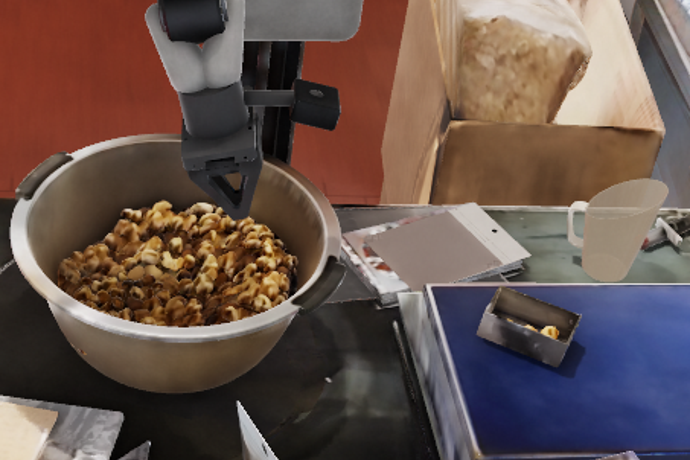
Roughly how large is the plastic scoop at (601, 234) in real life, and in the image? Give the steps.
Real size ≈ 10.5 cm
Edges: (583, 271), (628, 181)
Apparent size = √((628 - 583)² + (271 - 181)²) = 101 px
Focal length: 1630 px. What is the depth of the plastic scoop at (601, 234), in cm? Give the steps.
Depth = focal length × real size / apparent size = 1630 × 10.5 / 101 = 169.5 cm
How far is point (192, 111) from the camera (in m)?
1.42
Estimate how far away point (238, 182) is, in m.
1.62
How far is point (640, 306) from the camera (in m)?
1.50
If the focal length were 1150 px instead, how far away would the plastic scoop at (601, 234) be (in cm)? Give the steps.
Depth = focal length × real size / apparent size = 1150 × 10.5 / 101 = 119.6 cm
